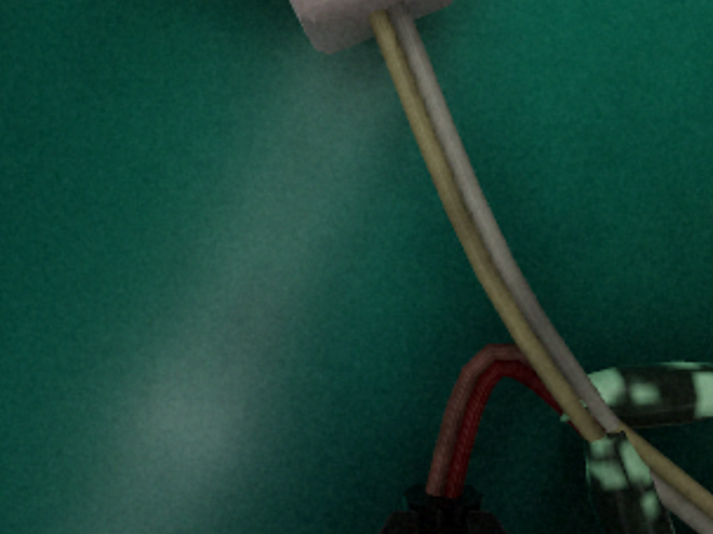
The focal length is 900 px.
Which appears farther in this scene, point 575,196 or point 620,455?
point 575,196

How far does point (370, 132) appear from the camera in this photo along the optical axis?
0.123 m

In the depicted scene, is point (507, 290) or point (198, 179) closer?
point (507, 290)

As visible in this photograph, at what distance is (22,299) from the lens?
0.124 m

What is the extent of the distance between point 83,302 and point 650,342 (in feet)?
0.253

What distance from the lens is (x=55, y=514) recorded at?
0.124m

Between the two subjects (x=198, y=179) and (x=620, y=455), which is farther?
(x=198, y=179)

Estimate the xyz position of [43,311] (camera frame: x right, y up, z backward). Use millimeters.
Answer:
(-41, -6, -124)

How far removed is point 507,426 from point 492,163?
0.036m

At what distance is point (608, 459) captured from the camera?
3.92 inches

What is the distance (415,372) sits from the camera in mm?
123

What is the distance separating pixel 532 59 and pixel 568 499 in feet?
0.200

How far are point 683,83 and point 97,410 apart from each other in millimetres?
92

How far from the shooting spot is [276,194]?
0.404ft

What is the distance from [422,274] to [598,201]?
1.04 inches

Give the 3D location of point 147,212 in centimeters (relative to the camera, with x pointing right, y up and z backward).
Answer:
(-2.8, 0.7, -12.4)

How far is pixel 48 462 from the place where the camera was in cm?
12.4

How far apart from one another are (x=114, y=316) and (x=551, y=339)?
0.194ft

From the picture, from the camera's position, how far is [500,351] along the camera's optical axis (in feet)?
0.341

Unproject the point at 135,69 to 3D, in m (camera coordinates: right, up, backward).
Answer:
(-0.029, 0.026, -0.124)

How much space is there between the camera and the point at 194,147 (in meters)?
0.123
